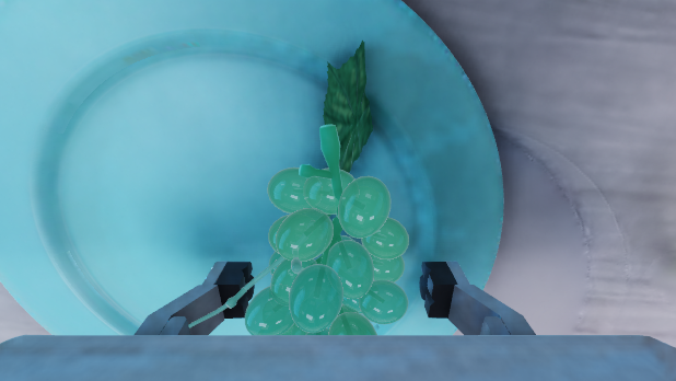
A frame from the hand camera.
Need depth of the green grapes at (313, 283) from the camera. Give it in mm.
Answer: 89 mm
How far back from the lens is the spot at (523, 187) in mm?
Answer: 149 mm
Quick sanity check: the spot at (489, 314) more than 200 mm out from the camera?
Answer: nope
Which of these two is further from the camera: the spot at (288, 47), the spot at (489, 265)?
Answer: the spot at (489, 265)
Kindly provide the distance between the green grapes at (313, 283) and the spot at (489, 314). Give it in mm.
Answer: 65 mm
